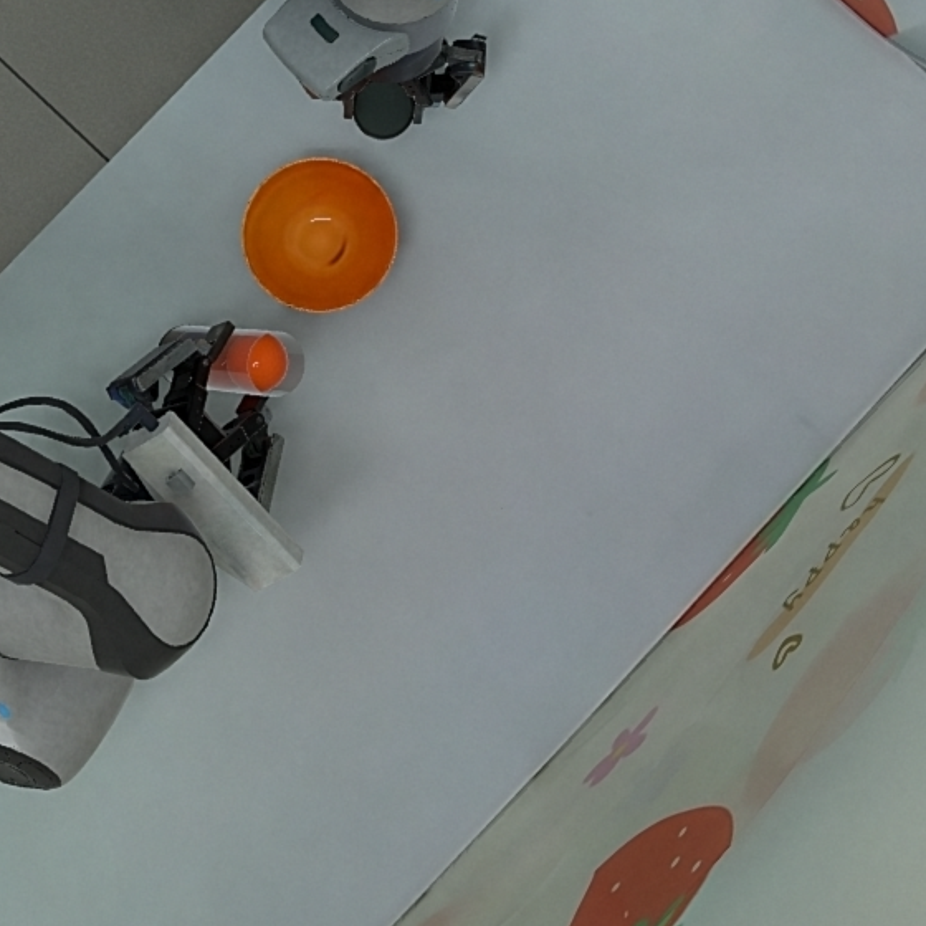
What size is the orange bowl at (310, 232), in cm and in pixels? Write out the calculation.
Real size ≈ 11.6 cm
Edge pixels: (319, 157), (319, 312)
Size in pixels = 312 - 157 = 155 px
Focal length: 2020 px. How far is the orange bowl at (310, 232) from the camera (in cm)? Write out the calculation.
Distance from the camera = focal length · real size / size in pixels = 2020 · 11.6 / 155 = 151.2 cm
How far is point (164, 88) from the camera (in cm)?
228.0
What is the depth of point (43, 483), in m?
1.049
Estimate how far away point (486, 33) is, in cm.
156.5
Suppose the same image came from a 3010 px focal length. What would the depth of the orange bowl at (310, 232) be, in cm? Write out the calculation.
Distance from the camera = focal length · real size / size in pixels = 3010 · 11.6 / 155 = 225.3 cm
